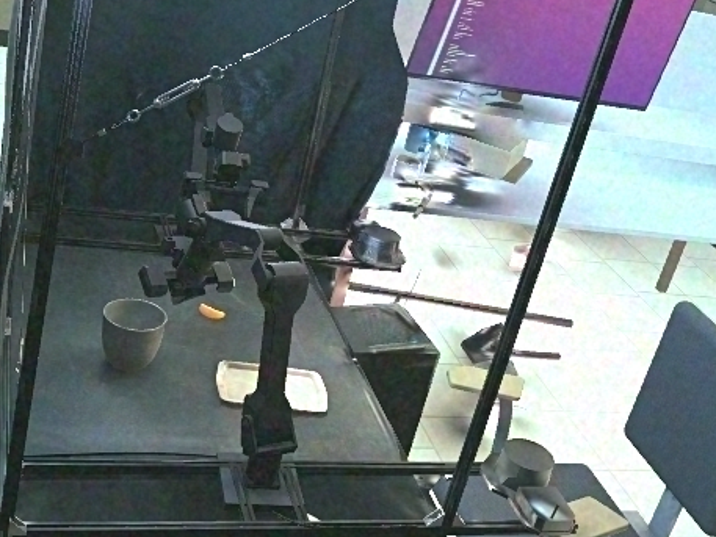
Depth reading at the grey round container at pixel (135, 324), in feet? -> 7.0
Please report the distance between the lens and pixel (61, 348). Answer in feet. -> 6.9
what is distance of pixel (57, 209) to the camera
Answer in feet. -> 4.6
